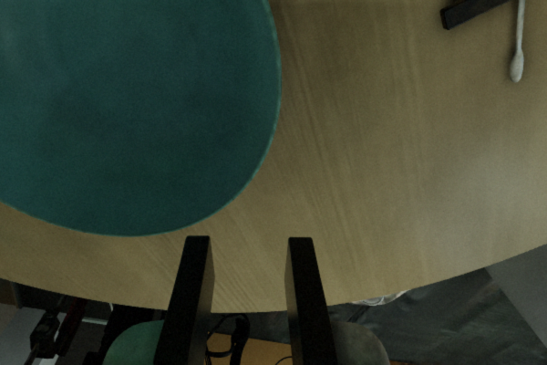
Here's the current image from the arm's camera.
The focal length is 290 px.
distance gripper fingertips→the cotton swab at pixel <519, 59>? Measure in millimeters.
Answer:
Approximately 203mm.
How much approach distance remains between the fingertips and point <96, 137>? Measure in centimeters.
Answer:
Approximately 11.6cm.
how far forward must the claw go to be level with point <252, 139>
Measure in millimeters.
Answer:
Approximately 76mm.
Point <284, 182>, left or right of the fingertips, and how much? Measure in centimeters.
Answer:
Right by 2.5cm.
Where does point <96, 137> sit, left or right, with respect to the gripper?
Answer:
Left.
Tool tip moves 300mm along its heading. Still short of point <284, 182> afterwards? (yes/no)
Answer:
No.
